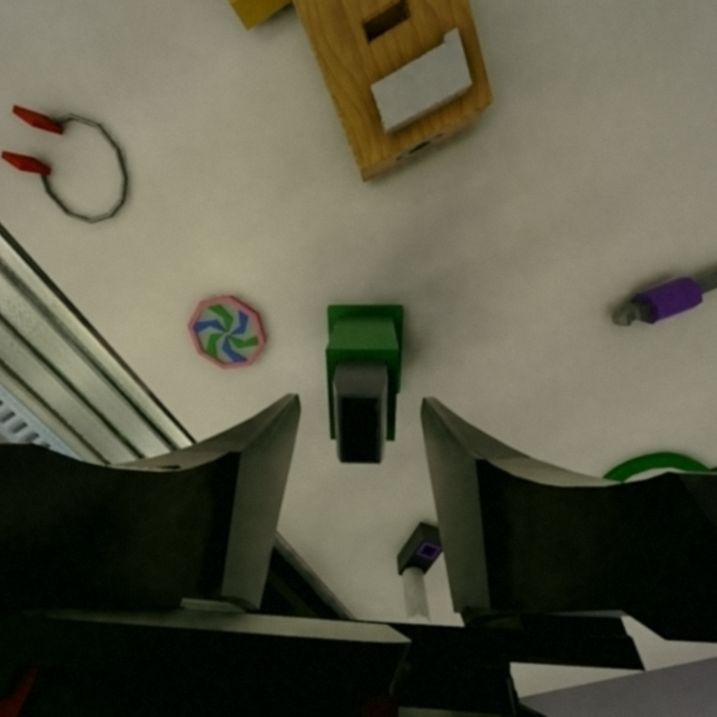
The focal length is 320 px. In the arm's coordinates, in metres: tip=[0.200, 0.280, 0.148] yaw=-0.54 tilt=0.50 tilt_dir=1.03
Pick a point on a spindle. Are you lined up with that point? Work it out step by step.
Spindle: at (645, 307)
Spot straight below the gripper: (364, 341)
Offset right in the picture ~ 0.150 m
Offset up in the picture ~ 0.027 m
Picture right, in the arm's axes = (cos(yaw), sin(yaw)) = (cos(-0.54), sin(-0.54)) = (0.858, -0.514)
Picture up, in the arm's axes = (-sin(yaw), cos(yaw)) = (0.514, 0.858)
Move = offset right * picture right + offset up * picture up = 0.150 * (0.858, -0.514) + 0.027 * (0.514, 0.858) = (0.143, -0.054) m
Goal = tip + move = (0.200, 0.280) + (0.143, -0.054) = (0.343, 0.226) m
Length of the move = sqrt(0.143**2 + (-0.054)**2) = 0.153 m
Lined up (within 0.02 m)? 0.153 >= 0.02, so no
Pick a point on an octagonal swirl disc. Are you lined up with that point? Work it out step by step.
Octagonal swirl disc: at (220, 322)
Spot straight below the gripper: (364, 341)
Offset right in the picture ~ -0.090 m
Offset up in the picture ~ 0.012 m
Picture right, in the arm's axes = (cos(yaw), sin(yaw)) = (cos(-0.54), sin(-0.54)) = (0.858, -0.514)
Picture up, in the arm's axes = (-sin(yaw), cos(yaw)) = (0.514, 0.858)
Move = offset right * picture right + offset up * picture up = -0.090 * (0.858, -0.514) + 0.012 * (0.514, 0.858) = (-0.071, 0.057) m
Goal = tip + move = (0.200, 0.280) + (-0.071, 0.057) = (0.129, 0.337) m
Length of the move = sqrt((-0.071)**2 + 0.057**2) = 0.091 m
Lined up (within 0.02 m)? 0.091 >= 0.02, so no
